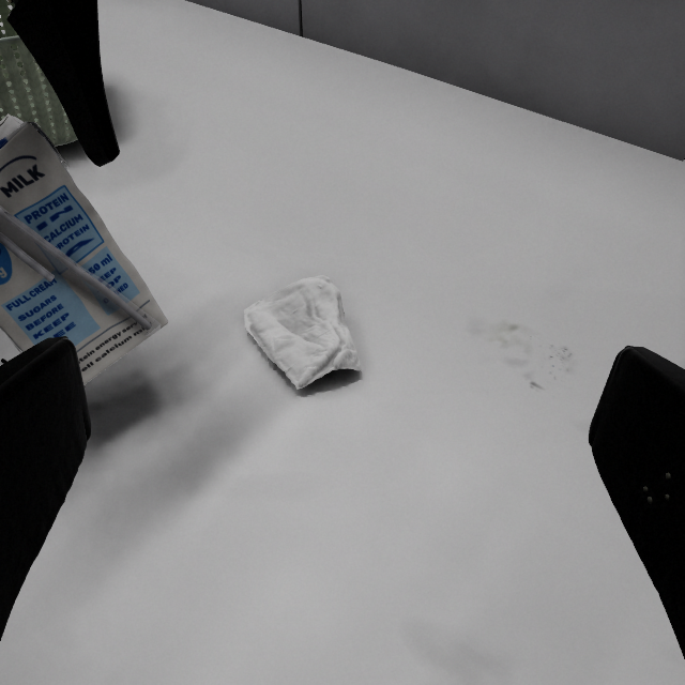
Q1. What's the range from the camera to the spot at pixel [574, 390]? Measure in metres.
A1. 0.370 metres

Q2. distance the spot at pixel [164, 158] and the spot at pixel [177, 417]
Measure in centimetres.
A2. 25.7 centimetres

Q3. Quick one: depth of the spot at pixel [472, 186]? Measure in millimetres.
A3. 503 millimetres

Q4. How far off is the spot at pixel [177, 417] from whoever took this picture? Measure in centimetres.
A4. 35.2 centimetres

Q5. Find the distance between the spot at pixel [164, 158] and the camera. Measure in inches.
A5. 20.5 inches

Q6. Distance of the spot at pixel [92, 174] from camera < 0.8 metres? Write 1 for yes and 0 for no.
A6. 1

